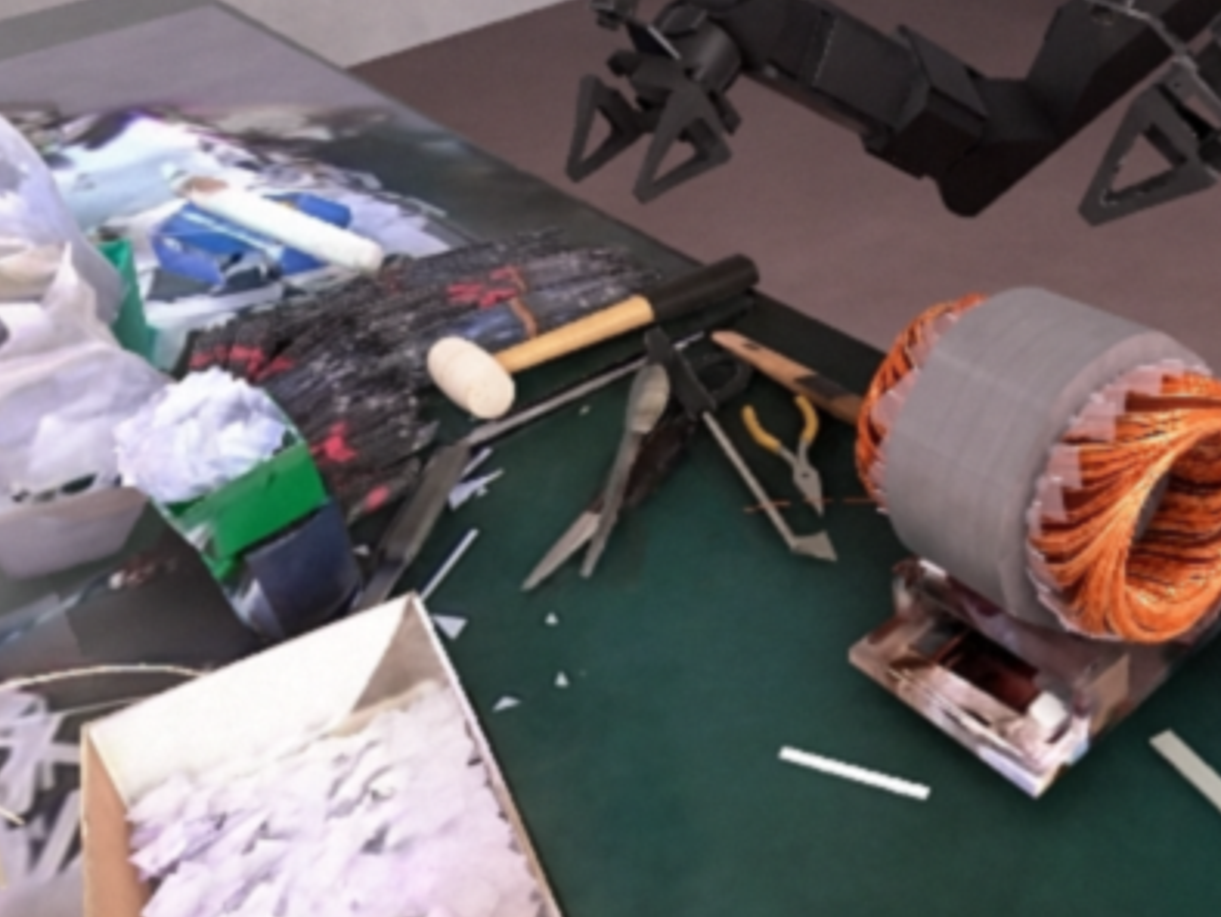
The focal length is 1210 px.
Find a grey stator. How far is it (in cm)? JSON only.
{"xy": [1021, 469], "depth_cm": 50.8}
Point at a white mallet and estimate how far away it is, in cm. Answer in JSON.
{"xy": [450, 373], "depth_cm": 89.3}
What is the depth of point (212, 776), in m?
0.620
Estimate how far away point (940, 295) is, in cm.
252.2
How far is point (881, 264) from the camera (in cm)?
267.2
